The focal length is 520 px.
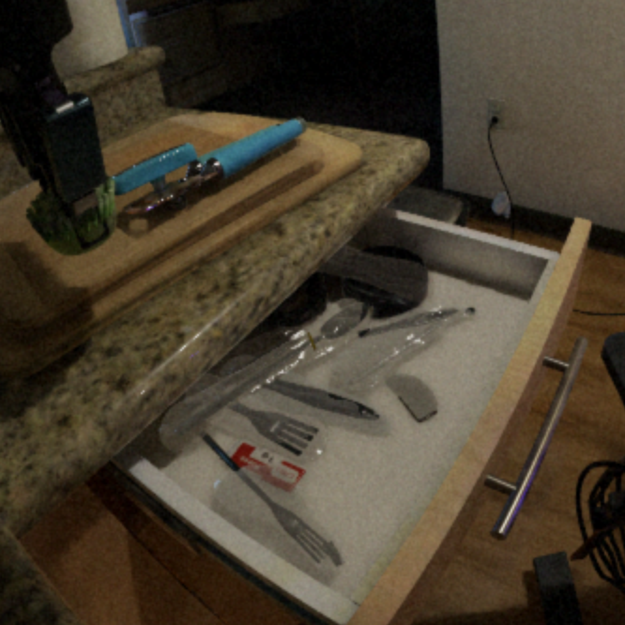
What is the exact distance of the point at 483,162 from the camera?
178.2 centimetres

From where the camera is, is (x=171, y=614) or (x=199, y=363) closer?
(x=199, y=363)

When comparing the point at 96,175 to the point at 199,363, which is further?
the point at 199,363

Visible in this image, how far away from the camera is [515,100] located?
155.1 cm

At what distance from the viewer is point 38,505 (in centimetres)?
28.7

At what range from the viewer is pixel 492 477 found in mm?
337

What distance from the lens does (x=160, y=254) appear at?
40.9 cm

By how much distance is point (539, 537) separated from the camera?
0.995 m

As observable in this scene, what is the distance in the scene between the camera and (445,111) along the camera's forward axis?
1.742 m

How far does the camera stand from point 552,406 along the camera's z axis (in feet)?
1.216

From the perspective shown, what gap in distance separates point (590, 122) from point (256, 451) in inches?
61.47

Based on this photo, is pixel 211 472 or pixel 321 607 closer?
pixel 321 607

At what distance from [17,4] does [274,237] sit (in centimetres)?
29.5

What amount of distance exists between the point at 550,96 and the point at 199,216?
1.489 meters

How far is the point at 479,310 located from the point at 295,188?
0.229m

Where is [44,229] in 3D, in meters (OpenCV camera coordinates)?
(-0.163, -0.047, 0.282)

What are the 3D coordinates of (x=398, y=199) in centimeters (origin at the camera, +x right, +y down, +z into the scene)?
(15.1, -19.4, 87.3)
